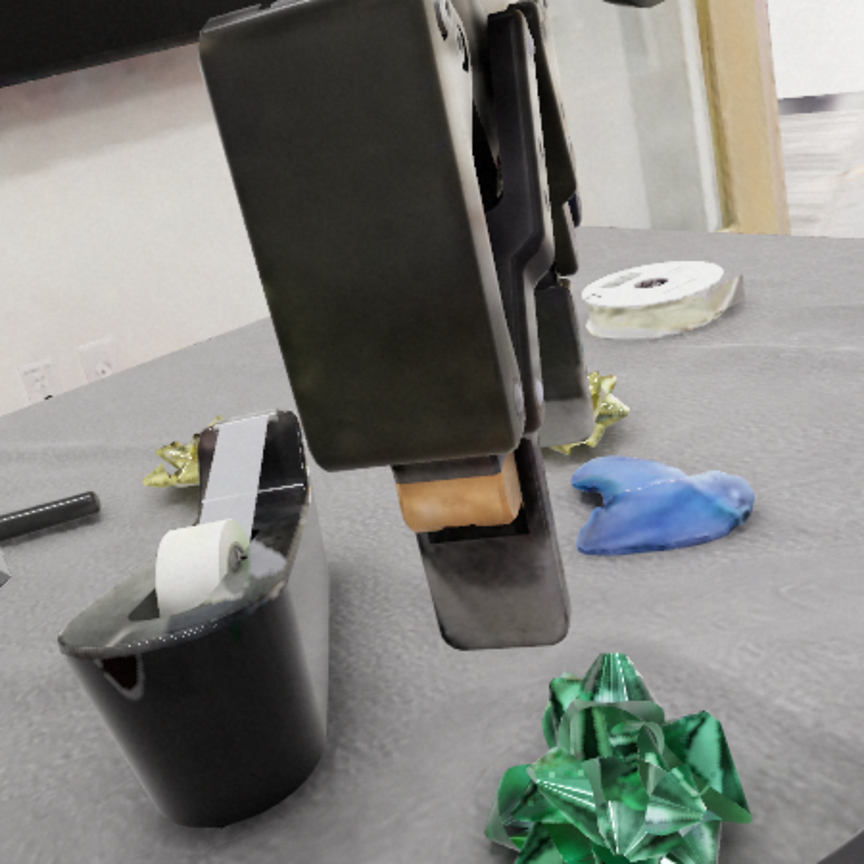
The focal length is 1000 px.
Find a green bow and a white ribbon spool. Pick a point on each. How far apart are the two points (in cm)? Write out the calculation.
Green bow: at (624, 788), depth ≈ 21.9 cm
White ribbon spool: at (653, 308), depth ≈ 55.3 cm
Gap across the image ≈ 16.8 cm
Depth gap = 55.3 - 21.9 = 33.4 cm
Distance = √(gap across the image² + depth gap²) = √(16.8² + 33.4²) = 37.4 cm
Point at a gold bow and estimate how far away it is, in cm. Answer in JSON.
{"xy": [189, 452], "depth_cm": 49.1}
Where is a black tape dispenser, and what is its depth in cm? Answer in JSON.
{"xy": [237, 661], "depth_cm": 25.3}
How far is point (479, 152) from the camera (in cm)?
15.2
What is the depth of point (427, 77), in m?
0.108
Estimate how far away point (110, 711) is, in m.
0.258
